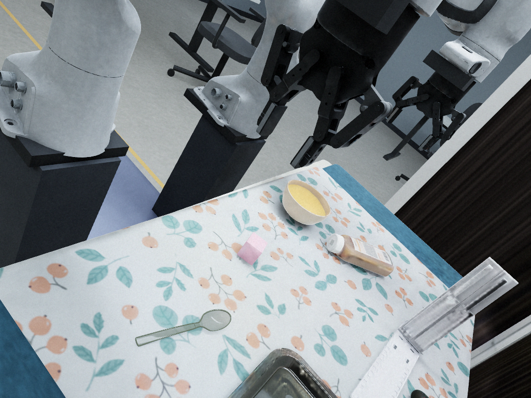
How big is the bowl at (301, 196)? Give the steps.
Actual size ≈ 11.0 cm
Edges: (286, 185), (321, 221)
Size in pixels = √((321 - 286)² + (221 - 185)²) = 50 px
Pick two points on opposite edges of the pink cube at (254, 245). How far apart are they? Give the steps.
Actual size ≈ 4.9 cm
Edges: (244, 260), (261, 237)
Size in pixels = √((261 - 244)² + (260 - 237)²) = 29 px
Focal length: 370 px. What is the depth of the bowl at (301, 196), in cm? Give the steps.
Depth = focal length × actual size / size in pixels = 370 × 11.0 / 50 = 81.4 cm
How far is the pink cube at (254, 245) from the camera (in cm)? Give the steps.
Depth = focal length × actual size / size in pixels = 370 × 4.9 / 29 = 62.5 cm
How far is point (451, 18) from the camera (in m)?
0.694
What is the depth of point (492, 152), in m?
1.377
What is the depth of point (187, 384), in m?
0.441
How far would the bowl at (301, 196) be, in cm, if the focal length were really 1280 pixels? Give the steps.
Depth = focal length × actual size / size in pixels = 1280 × 11.0 / 50 = 281.6 cm
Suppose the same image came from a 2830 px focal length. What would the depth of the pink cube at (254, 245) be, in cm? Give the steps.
Depth = focal length × actual size / size in pixels = 2830 × 4.9 / 29 = 478.2 cm
